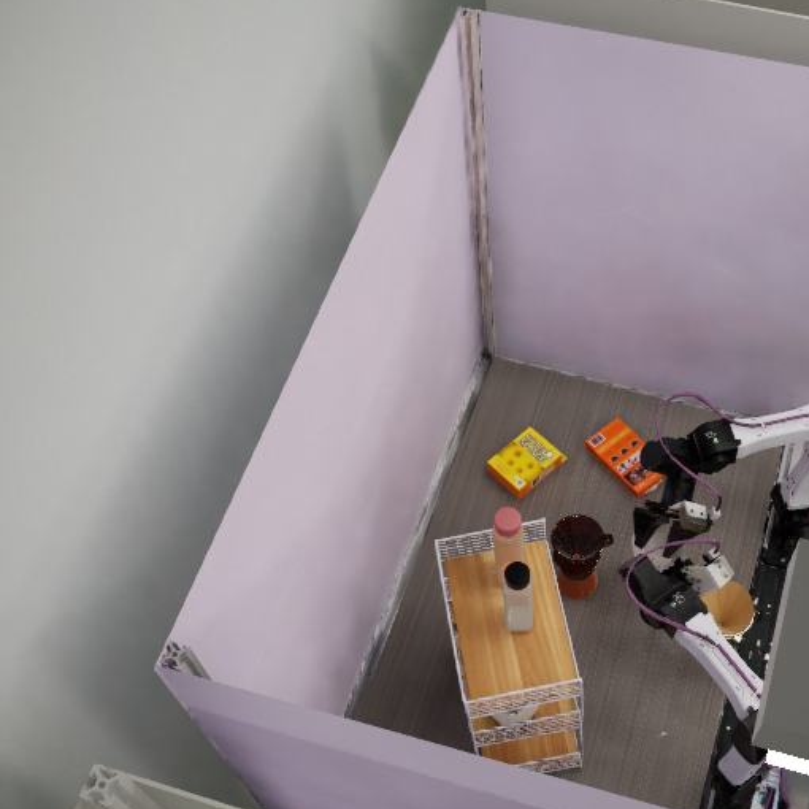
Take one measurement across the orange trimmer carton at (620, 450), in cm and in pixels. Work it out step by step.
Physical size ≈ 18.2 cm
Endpoints: (599, 430), (656, 485)
Size in the image = √((656 − 599)² + (485 − 430)²) = 79 px
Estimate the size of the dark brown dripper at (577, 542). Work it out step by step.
Physical size ≈ 12.1 cm
Endpoints: (561, 569), (593, 519)
Size in the image = √((593 − 561)² + (569 − 519)²) = 59 px
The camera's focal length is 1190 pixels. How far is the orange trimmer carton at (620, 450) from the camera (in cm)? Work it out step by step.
Distance = focal length × physical size ÷ size in the image = 1190 × 18.2 ÷ 79 = 274.2 cm
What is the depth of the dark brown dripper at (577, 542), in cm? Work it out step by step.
Distance = focal length × physical size ÷ size in the image = 1190 × 12.1 ÷ 59 = 244.1 cm
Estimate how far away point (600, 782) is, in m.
2.321
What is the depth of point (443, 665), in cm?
244.6
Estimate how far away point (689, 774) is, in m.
2.325
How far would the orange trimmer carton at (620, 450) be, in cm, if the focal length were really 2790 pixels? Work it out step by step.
Distance = focal length × physical size ÷ size in the image = 2790 × 18.2 ÷ 79 = 642.8 cm
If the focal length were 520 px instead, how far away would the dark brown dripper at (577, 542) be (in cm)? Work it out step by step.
Distance = focal length × physical size ÷ size in the image = 520 × 12.1 ÷ 59 = 106.6 cm
